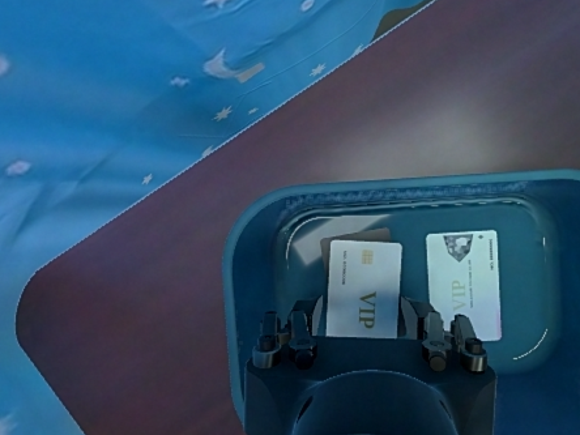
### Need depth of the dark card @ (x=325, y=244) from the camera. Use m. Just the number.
0.243

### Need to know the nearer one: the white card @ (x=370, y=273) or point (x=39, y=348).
white card @ (x=370, y=273)

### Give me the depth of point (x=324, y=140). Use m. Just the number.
0.248

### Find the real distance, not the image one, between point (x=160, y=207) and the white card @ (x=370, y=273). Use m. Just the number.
0.174

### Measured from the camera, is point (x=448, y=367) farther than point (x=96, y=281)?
No.

